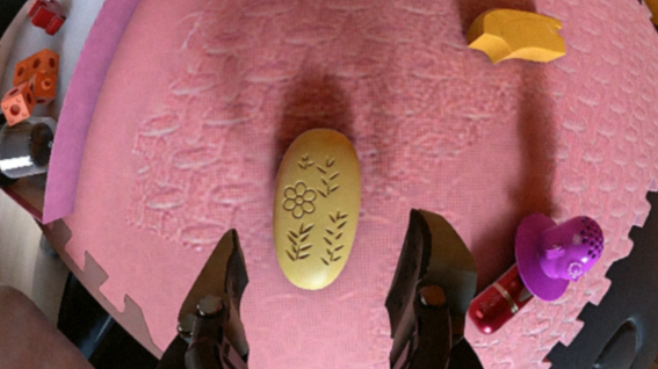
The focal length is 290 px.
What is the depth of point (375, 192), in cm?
15.4
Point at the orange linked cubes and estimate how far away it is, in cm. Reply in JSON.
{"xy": [45, 85], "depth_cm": 12.0}
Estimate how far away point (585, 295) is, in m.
0.166
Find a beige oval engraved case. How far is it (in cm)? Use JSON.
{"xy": [310, 241], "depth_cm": 13.1}
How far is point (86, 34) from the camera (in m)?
0.129
